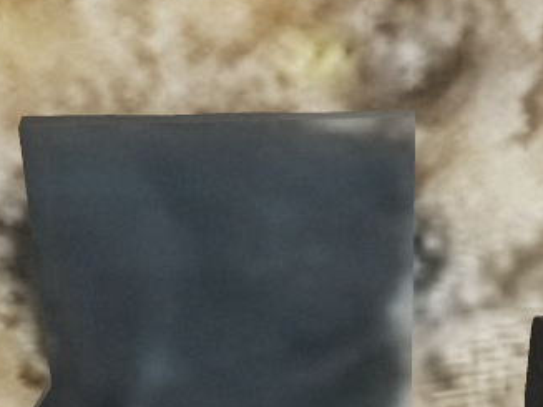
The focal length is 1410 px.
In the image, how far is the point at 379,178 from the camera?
0.182 metres

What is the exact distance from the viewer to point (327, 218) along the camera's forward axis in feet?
0.604

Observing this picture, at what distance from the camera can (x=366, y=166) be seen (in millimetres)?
181

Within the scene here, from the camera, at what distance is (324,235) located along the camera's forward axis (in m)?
0.185

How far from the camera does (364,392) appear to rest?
196 mm

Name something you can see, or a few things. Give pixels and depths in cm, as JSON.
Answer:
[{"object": "dark blue-grey flat plate", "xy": [180, 379], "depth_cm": 19.5}]

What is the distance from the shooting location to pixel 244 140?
0.179 meters

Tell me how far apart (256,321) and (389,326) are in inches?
0.71

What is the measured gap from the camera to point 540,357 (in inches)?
6.80

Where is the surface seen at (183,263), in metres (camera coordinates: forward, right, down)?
(0.187, -0.012, 0.008)

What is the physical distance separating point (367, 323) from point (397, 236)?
14 mm

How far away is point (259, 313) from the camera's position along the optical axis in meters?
0.191

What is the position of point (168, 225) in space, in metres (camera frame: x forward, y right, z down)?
(0.185, -0.013, 0.003)

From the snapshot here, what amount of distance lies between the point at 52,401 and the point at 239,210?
0.131 feet
